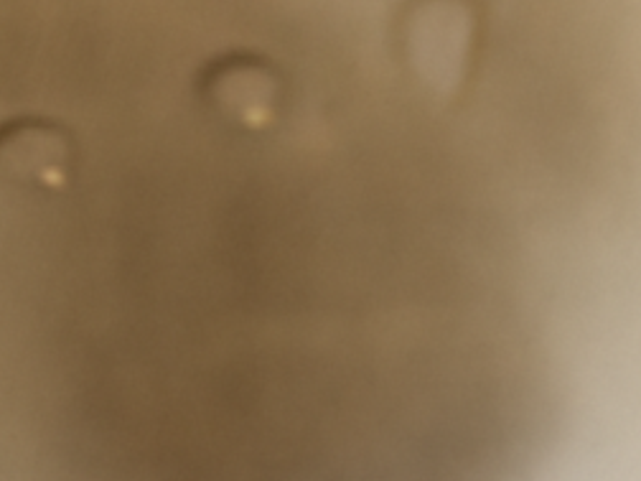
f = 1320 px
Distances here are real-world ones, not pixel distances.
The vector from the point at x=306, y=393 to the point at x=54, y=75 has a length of 43 mm.
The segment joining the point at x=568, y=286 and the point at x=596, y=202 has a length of 10 mm.
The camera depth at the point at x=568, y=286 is 130 mm.
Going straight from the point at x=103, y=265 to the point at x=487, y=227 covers 37 mm.
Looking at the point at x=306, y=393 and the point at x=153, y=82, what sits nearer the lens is the point at x=153, y=82.
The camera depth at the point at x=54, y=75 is 114 mm.
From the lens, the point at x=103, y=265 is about 125 mm away.
